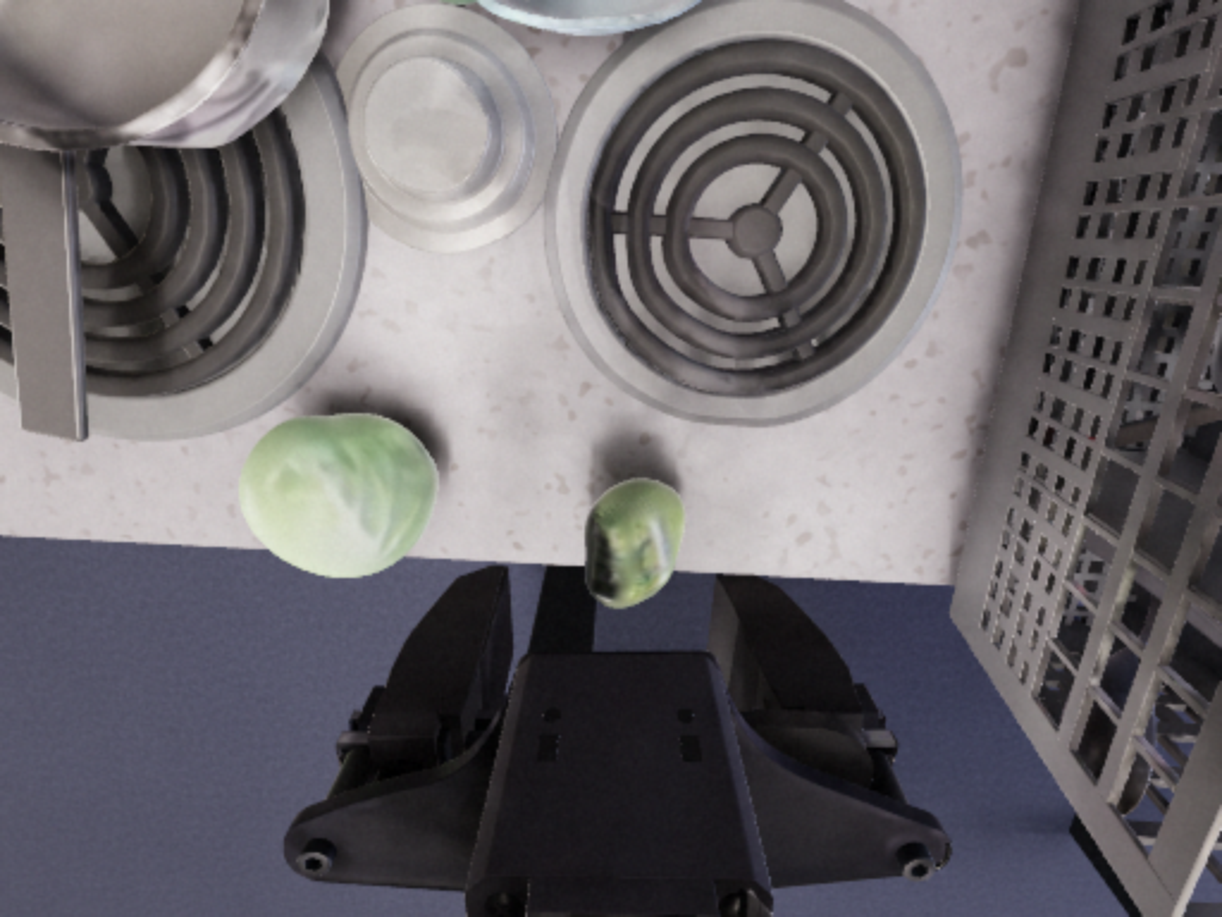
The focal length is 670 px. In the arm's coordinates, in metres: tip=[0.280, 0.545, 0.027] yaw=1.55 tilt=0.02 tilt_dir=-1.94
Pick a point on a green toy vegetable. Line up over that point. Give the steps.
Green toy vegetable: at (650, 531)
Where the gripper would land: (616, 553)
Offset right in the image ≈ 0.011 m
Offset up in the image ≈ 0.004 m
Image right, in the arm's axes = (cos(yaw), sin(yaw)) = (cos(1.55), sin(1.55)) = (0.021, 1.000)
Image up, in the arm's axes = (-sin(yaw), cos(yaw)) = (-1.000, 0.021)
Move = offset right * image right + offset up * image up = 0.011 * (0.021, 1.000) + 0.004 * (-1.000, 0.021) = (-0.004, 0.011) m
Target = tip + move = (0.280, 0.545) + (-0.004, 0.011) = (0.276, 0.556) m
Length of the move = sqrt((-0.004)^2 + 0.011^2) = 0.012 m
Lined up already (within 0.02 m)? 0.012 < 0.02, so yes
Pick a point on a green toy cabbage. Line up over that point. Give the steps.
Green toy cabbage: at (325, 469)
Where the gripper would land: (616, 553)
Offset right in the image ≈ -0.077 m
Offset up in the image ≈ 0.029 m
Image right, in the arm's axes = (cos(yaw), sin(yaw)) = (cos(1.55), sin(1.55)) = (0.021, 1.000)
Image up, in the arm's axes = (-sin(yaw), cos(yaw)) = (-1.000, 0.021)
Move = offset right * image right + offset up * image up = -0.077 * (0.021, 1.000) + 0.029 * (-1.000, 0.021) = (-0.031, -0.076) m
Target = tip + move = (0.280, 0.545) + (-0.031, -0.076) = (0.249, 0.469) m
Length of the move = sqrt((-0.031)^2 + (-0.076)^2) = 0.082 m
Lined up already (within 0.02 m)? 0.082 >= 0.02, so no
